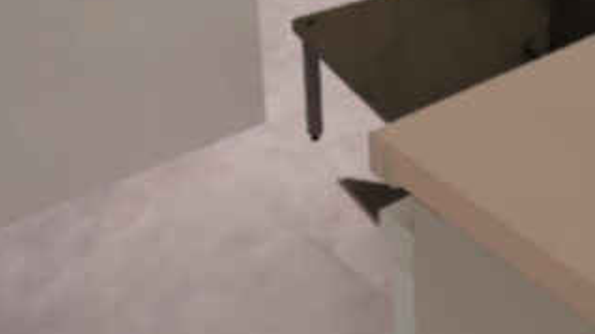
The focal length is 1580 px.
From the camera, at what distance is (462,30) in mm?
1824

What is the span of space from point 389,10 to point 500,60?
17.5 centimetres

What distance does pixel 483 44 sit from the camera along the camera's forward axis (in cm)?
179.7

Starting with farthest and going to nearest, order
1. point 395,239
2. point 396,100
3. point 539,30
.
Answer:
1. point 539,30
2. point 396,100
3. point 395,239

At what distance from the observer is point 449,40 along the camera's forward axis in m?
1.808

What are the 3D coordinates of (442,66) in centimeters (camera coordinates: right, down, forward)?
(16.1, -11.2, 176.0)

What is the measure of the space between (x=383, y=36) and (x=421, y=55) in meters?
0.062

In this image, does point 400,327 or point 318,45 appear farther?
point 318,45

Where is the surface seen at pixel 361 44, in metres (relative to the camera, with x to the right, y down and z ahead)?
(0.073, -0.141, 1.810)

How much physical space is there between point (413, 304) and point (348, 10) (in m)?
1.126

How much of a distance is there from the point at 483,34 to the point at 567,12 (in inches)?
5.52

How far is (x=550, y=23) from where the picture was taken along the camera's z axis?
1.738m

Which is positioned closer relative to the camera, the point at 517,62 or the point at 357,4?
the point at 517,62

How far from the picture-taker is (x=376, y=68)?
1763 millimetres

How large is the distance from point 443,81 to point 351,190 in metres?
0.186

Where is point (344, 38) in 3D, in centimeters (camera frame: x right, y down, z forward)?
(5.4, -14.8, 182.3)

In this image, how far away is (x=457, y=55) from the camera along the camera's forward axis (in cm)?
177.9

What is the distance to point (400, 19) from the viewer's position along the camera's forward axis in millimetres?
1854

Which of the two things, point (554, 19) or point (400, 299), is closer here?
point (400, 299)

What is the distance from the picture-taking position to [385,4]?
1.886 meters

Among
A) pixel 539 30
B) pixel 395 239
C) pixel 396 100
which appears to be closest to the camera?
pixel 395 239

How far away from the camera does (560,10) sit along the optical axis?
1712 millimetres

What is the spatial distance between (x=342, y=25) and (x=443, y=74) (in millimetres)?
163
